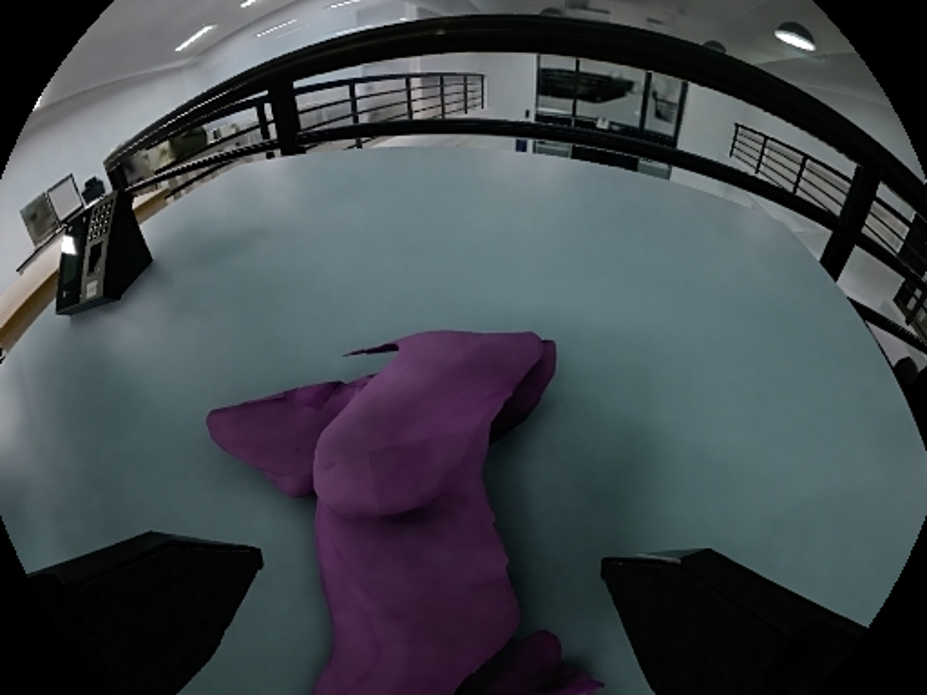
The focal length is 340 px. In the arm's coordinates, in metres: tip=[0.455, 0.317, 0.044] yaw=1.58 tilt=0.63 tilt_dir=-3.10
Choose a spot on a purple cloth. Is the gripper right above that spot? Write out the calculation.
Purple cloth: pixel (370, 451)
Where the gripper would land: (437, 590)
Error right in the picture ≈ -0.019 m
Error up in the picture ≈ 0.038 m
Picture right, in the arm's axes = (cos(yaw), sin(yaw)) = (cos(1.58), sin(1.58)) = (-0.009, 1.000)
Picture up, in the arm's axes = (-sin(yaw), cos(yaw)) = (-1.000, -0.009)
Move = error right × picture right + error up × picture up = -0.019 × (-0.009, 1.000) + 0.038 × (-1.000, -0.009) = (-0.038, -0.019) m
Target = tip + move = (0.455, 0.317) + (-0.038, -0.019) = (0.417, 0.298) m
Length of the move = √((-0.038)² + (-0.019)²) = 0.042 m
Lined up (within 0.02 m)? 0.042 ≥ 0.02, so no
